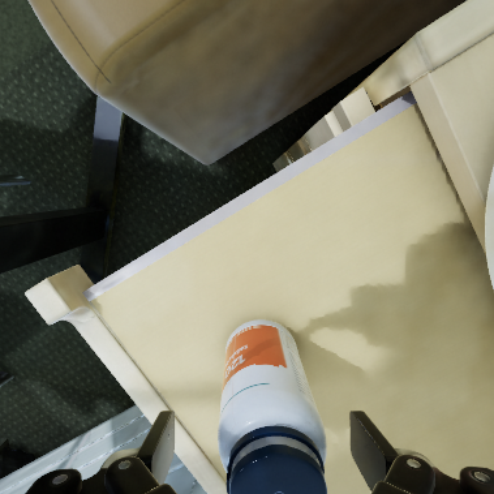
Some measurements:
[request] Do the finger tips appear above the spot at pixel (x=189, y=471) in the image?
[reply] yes
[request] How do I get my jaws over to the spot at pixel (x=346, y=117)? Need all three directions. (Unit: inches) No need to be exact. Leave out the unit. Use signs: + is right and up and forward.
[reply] (2, 7, 2)
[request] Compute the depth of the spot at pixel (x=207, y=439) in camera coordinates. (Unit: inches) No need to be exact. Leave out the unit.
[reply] 9
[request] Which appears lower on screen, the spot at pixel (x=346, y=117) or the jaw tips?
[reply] the jaw tips
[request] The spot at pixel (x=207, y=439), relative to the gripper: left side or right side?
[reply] left
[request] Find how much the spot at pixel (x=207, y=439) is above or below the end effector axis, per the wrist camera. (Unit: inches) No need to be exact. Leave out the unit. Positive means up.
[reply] -2
